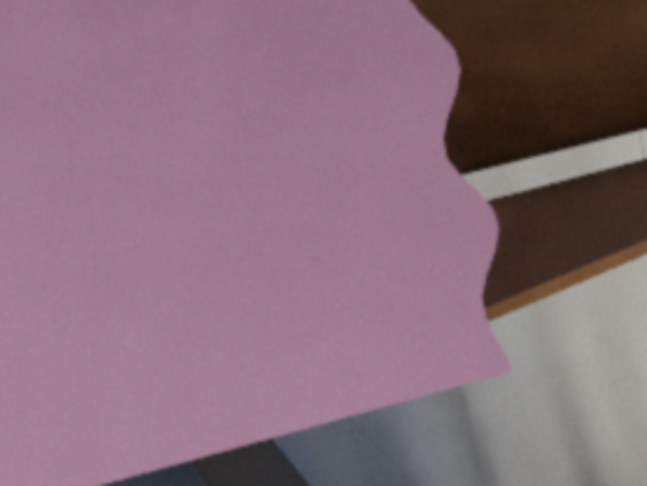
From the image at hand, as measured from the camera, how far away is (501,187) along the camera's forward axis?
1.106 meters

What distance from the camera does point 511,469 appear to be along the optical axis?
126.0cm

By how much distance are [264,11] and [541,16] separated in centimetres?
12.3

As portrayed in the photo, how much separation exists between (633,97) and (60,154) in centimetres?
14.1

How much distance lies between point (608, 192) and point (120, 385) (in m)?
0.120

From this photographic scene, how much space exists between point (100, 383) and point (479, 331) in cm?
3.6

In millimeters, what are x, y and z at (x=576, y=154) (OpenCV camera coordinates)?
(131, -46, 971)

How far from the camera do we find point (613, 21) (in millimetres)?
289

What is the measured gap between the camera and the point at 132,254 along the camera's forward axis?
0.568 feet

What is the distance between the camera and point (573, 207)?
272 millimetres

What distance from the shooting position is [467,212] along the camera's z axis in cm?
17.7

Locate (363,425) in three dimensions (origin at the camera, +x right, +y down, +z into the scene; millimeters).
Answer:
(36, 163, 1692)

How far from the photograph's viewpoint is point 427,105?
175 mm

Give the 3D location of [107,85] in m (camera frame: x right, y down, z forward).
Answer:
(-0.020, -0.014, 0.171)

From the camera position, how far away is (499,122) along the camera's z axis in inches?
11.46

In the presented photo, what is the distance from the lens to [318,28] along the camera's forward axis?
0.173 meters
